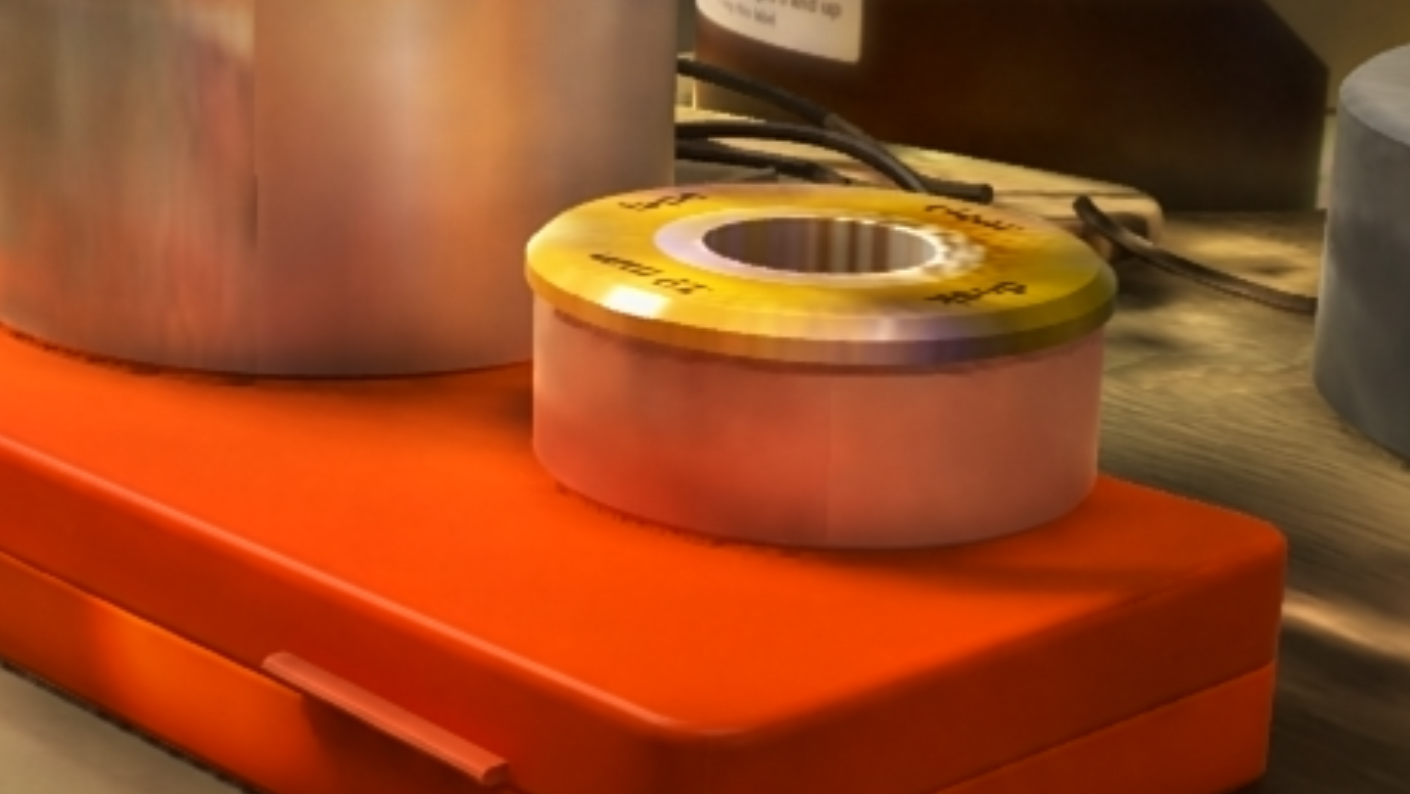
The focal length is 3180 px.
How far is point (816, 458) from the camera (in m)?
0.332
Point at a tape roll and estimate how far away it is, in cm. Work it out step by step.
Pixel: (957, 412)
Edge pixels: (534, 367), (1103, 367)
Apparent span = 1103 - 534 = 569 px
Actual span: about 6.2 cm
Depth = focal length * actual span / apparent span = 3180 * 6.2 / 569 = 34.7 cm
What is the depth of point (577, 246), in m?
0.355
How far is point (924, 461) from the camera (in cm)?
33.2
